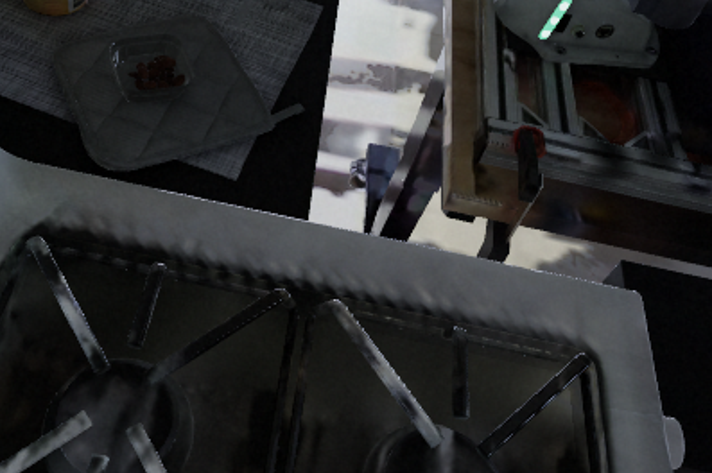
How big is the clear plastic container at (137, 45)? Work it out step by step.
Real size: about 9.5 cm
Opposite edges: (113, 73), (191, 62)
Size in pixels = sqrt((191 - 113)^2 + (73 - 62)^2) = 79 px
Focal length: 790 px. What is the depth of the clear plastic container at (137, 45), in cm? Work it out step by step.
Distance from the camera = focal length * real size / size in pixels = 790 * 9.5 / 79 = 95.0 cm
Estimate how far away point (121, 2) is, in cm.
102.7
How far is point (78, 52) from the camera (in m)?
0.940
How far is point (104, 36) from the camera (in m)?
0.964
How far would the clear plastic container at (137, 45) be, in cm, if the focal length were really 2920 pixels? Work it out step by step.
Distance from the camera = focal length * real size / size in pixels = 2920 * 9.5 / 79 = 351.1 cm
